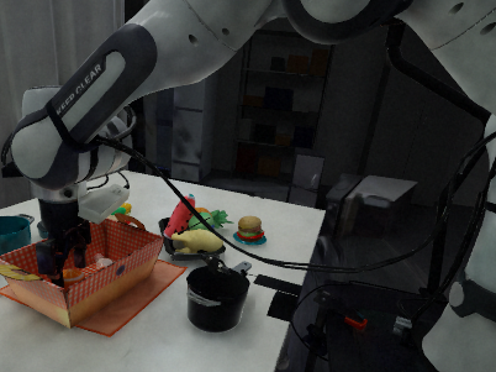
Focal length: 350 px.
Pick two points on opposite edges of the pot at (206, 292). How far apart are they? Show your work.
Real span: about 10.7 cm
Edges: (187, 297), (246, 297)
Span in pixels = 246 - 187 = 59 px
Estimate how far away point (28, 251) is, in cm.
66.7
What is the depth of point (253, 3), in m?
0.377
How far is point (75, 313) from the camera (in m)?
0.600
